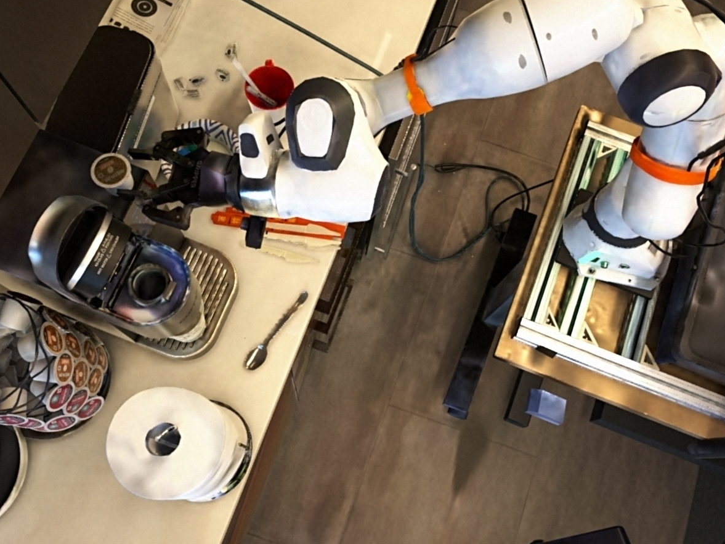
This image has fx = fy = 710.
[request] For my depth test, please say which of pixel column 461, row 539 and the silver spoon @ column 253, row 360 is the farther object.
[reply] pixel column 461, row 539
[request] For my depth test, please say which of the white coffee pod @ column 112, row 171 and pixel column 352, row 357 is the farther object.
[reply] pixel column 352, row 357
[request] For my depth test, please say which of pixel column 587, row 470 and pixel column 177, row 330 is the farther object.
[reply] pixel column 587, row 470
[request] For my depth test, please say which of pixel column 532, row 63 and pixel column 449, row 479 is the farther object.
[reply] pixel column 449, row 479
[request] I need to know if pixel column 319, row 357 is closer than 3 m to the camera.
[reply] yes
[request] Roughly how far is pixel column 177, row 330 from the silver spoon @ column 253, row 360 in the actual scene? Answer in m. Number only.
[reply] 0.24
